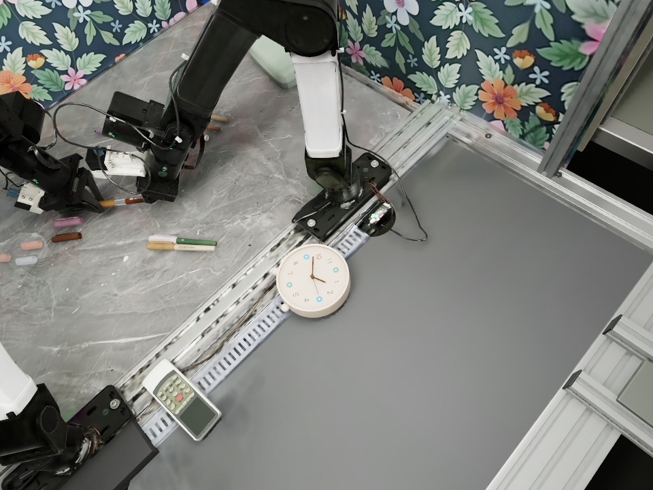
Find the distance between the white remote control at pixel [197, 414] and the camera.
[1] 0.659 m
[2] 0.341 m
1
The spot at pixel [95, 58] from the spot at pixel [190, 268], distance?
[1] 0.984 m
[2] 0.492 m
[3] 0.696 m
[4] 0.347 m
3
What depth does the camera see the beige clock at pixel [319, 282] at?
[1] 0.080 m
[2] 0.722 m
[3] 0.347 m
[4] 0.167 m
2
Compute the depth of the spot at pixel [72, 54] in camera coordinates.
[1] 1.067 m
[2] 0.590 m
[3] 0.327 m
1
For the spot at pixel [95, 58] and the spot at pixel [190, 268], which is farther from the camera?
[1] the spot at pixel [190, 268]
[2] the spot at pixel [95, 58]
2
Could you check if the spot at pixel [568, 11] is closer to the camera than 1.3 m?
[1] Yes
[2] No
1
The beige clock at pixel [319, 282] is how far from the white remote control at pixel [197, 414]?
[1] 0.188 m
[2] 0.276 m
2
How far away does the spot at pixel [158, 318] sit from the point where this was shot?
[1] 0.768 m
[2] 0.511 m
1
